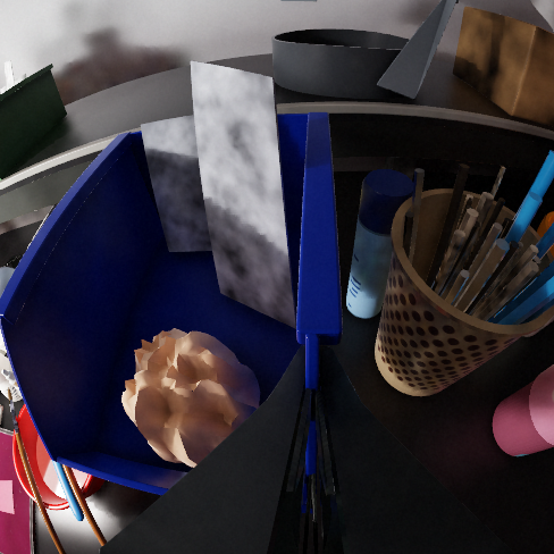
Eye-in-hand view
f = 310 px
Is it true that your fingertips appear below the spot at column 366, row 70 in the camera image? yes
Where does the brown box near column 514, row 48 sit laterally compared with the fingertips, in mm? right: 177
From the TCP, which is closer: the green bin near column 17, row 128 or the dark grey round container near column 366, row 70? dark grey round container
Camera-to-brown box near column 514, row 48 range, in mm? 169
